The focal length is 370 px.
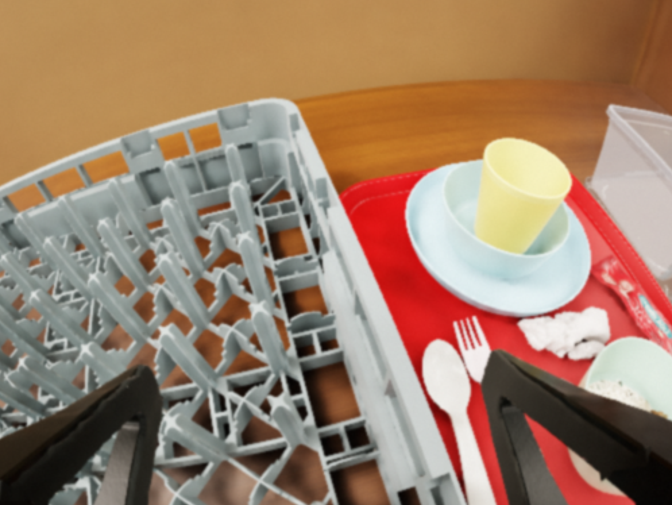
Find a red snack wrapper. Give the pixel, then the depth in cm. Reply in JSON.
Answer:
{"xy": [649, 317], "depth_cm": 25.7}

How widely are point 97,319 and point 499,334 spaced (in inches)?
13.52

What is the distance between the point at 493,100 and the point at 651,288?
0.38 metres

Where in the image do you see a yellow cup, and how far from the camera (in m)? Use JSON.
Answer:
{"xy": [516, 177], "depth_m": 0.311}

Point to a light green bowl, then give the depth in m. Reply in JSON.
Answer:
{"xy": [656, 374], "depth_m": 0.208}

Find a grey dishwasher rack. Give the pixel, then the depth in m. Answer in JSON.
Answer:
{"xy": [251, 151], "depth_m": 0.365}

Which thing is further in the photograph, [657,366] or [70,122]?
[70,122]

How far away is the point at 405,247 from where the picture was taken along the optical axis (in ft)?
1.09

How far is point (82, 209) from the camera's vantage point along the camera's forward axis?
0.32 meters

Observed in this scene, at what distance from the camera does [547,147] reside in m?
0.45

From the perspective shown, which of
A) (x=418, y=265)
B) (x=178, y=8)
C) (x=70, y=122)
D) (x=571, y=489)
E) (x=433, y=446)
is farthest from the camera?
(x=70, y=122)

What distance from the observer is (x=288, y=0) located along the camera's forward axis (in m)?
0.41

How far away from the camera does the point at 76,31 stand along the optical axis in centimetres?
33.7

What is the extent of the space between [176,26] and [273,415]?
18.58 inches

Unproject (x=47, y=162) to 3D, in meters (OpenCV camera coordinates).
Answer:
(-0.447, -0.147, 0.446)

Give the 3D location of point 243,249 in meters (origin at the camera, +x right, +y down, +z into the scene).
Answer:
(-0.056, -0.002, 0.222)

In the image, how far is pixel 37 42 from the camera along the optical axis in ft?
1.05

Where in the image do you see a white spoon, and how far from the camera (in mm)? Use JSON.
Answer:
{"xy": [443, 365], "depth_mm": 254}

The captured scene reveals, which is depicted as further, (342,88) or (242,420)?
(342,88)

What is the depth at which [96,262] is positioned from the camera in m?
0.31

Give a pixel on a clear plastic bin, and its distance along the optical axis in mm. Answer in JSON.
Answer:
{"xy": [642, 165], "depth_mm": 279}

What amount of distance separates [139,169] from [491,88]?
55.9 cm

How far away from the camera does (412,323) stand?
28.2 cm
